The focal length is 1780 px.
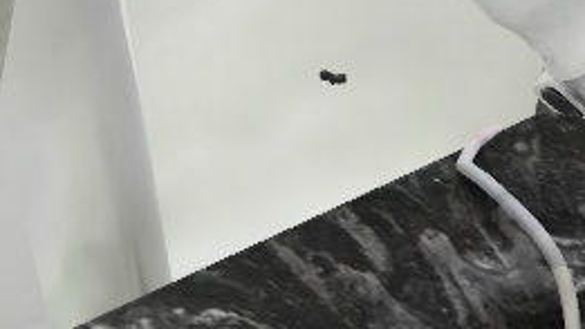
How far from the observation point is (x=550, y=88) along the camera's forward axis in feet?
2.95

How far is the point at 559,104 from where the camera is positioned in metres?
0.92

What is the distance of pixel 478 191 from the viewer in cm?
109.3

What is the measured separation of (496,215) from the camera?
1072 mm

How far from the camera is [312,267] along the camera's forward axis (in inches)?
41.26

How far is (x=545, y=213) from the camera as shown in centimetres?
107.0

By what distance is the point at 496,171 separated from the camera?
3.636 ft

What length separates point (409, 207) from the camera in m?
1.09

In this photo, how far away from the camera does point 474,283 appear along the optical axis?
40.30 inches

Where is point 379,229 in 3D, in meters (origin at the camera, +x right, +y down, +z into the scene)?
(0.053, 0.039, 1.072)
